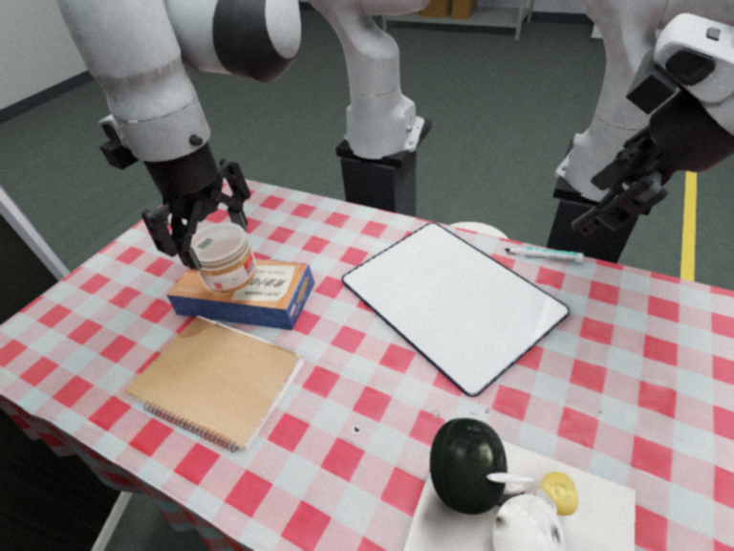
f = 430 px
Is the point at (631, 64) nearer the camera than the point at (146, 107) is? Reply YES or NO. NO
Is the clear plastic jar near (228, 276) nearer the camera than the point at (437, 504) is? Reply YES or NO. NO
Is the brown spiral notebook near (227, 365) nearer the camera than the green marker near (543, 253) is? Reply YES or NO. YES
